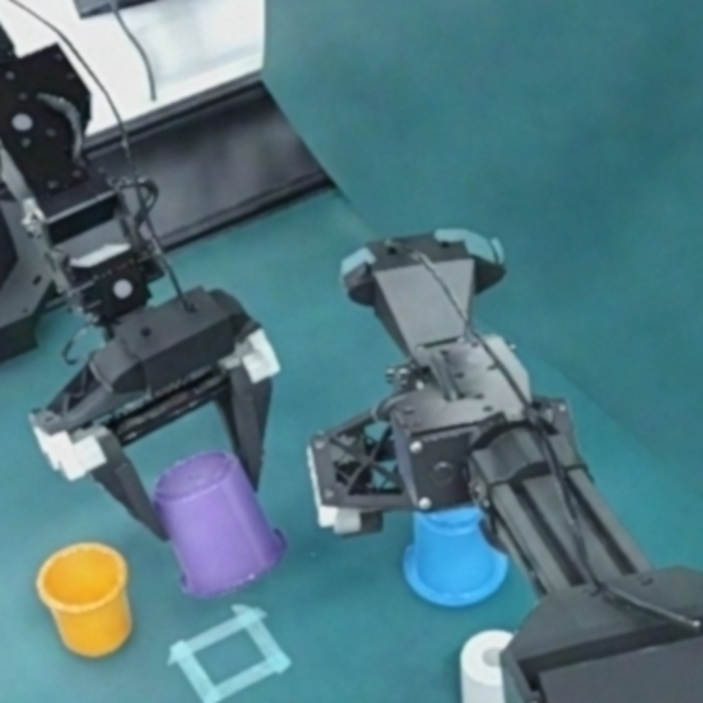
Q: Is the surface at x=449, y=531 at less than 50 centimeters from the camera?
A: Nope
Q: Depth of the surface at x=337, y=479 from the viewer, in cm?
A: About 92 centimeters
Q: Tell me: the surface at x=227, y=283 or the surface at x=599, y=122, which is nearer the camera?
A: The surface at x=599, y=122
Q: How far is the surface at x=395, y=681 away from the purple cup seen at x=200, y=496, in cm?
A: About 21 centimeters
